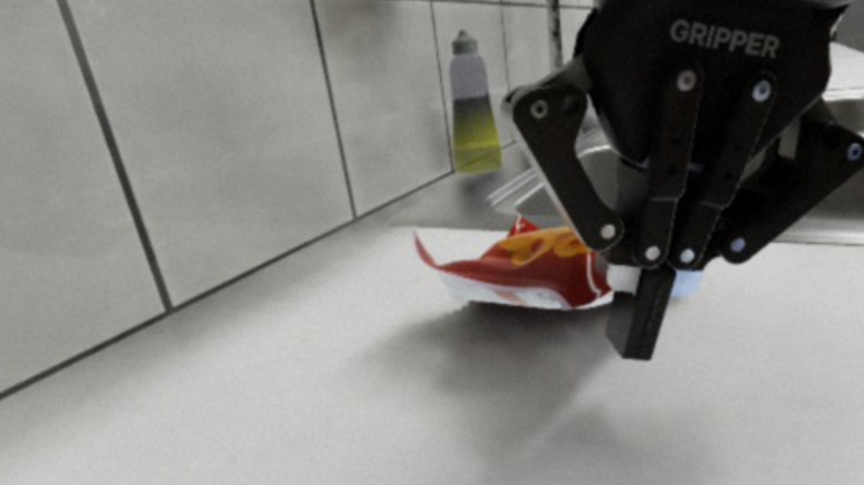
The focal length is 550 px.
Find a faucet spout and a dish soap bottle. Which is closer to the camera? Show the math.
Faucet spout: pixel (550, 2), depth ≈ 75.5 cm
Dish soap bottle: pixel (473, 118), depth ≈ 63.0 cm
Depths: 63.0 < 75.5
Answer: dish soap bottle
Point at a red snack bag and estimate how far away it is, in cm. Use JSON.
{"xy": [539, 278], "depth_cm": 23.4}
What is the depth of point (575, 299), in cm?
21.4
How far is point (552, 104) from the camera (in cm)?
16.7
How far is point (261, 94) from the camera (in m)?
0.419
